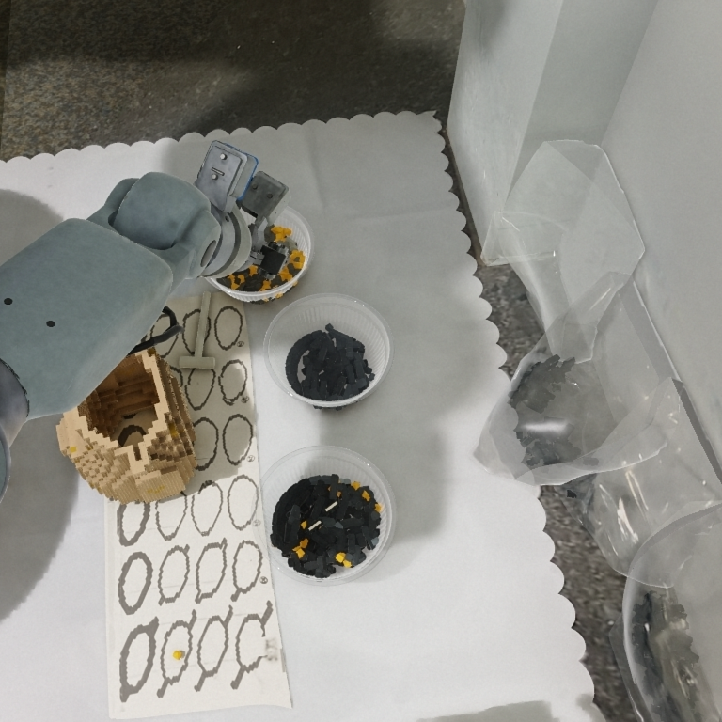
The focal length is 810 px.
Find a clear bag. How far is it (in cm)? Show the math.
Location: (552, 392)
Edge pixels: (513, 480), (648, 315)
Span in the image = √((648 - 513)² + (480 - 315)²) = 213 px
Actual span ≈ 21.4 cm
Distance = focal length × actual span / span in the image = 810 × 21.4 / 213 = 81.4 cm
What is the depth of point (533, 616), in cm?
81.2
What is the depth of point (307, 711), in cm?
78.4
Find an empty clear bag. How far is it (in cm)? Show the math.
Location: (538, 229)
Edge pixels: (521, 173), (594, 282)
Span in the image = √((594 - 521)² + (282 - 173)²) = 131 px
Actual span ≈ 13.8 cm
Distance = focal length × actual span / span in the image = 810 × 13.8 / 131 = 85.3 cm
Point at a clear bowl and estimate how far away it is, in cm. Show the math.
Location: (267, 487)
Edge pixels: (251, 516), (397, 516)
Span in the image = 397 - 251 = 146 px
Actual span ≈ 14.7 cm
Distance = focal length × actual span / span in the image = 810 × 14.7 / 146 = 81.6 cm
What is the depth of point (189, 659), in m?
0.813
